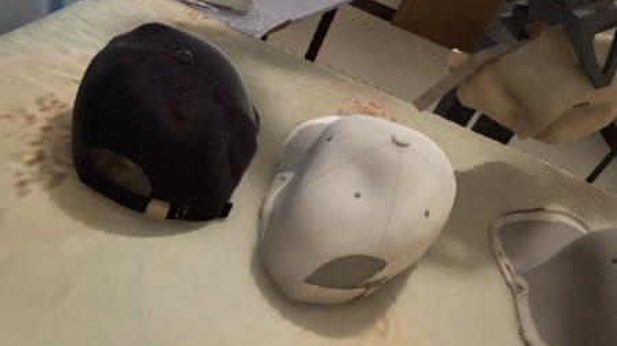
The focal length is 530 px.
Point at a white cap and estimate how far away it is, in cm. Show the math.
Position in the image: (326, 218)
Edge pixels: (321, 303), (386, 121)
Size in pixels = sqrt((386 - 321)**2 + (303 - 121)**2) = 193 px
Physical size ~ 15.8 cm
Depth = focal length * physical size / size in pixels = 530 * 15.8 / 193 = 43.4 cm
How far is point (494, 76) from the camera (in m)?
0.564
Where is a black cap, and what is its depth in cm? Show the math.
Position in the image: (199, 121)
Edge pixels: (78, 85), (251, 161)
Size in pixels = sqrt((251 - 78)**2 + (161 - 85)**2) = 189 px
Physical size ~ 16.1 cm
Depth = focal length * physical size / size in pixels = 530 * 16.1 / 189 = 45.1 cm
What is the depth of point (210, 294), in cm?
39.6
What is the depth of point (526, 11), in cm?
56.4
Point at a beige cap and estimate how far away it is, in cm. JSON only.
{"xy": [554, 91], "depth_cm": 52.2}
